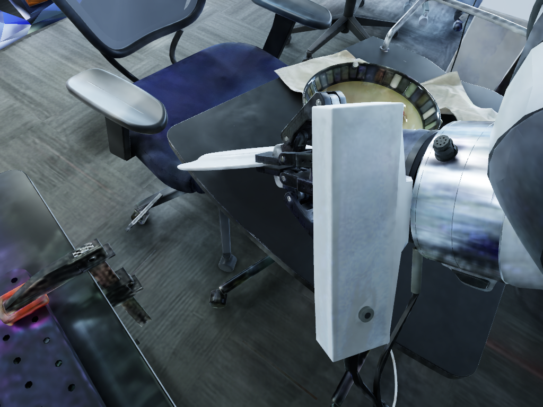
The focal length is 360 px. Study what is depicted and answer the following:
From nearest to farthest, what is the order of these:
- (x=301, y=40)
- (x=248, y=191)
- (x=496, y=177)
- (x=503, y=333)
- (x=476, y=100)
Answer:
(x=496, y=177) < (x=248, y=191) < (x=476, y=100) < (x=503, y=333) < (x=301, y=40)

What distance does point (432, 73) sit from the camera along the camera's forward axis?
0.673m

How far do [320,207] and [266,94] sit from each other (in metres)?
0.479

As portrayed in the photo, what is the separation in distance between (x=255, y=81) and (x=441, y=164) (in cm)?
90.6

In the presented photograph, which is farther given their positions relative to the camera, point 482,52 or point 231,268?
point 482,52

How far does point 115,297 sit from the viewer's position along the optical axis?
421 millimetres

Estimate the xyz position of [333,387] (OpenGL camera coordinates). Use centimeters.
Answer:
(17.6, -52.1, -100.5)

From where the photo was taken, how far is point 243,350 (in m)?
1.049

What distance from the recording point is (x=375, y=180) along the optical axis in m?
0.169

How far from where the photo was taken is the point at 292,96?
61.4 cm

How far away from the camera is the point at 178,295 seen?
113.2 centimetres

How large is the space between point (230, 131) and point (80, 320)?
1.091ft

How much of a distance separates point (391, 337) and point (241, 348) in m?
0.892

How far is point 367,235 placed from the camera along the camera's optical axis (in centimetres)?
17.6

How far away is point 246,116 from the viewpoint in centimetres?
57.9

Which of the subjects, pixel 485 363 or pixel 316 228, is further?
pixel 485 363

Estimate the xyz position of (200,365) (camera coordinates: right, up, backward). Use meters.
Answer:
(-0.205, -0.465, -1.020)
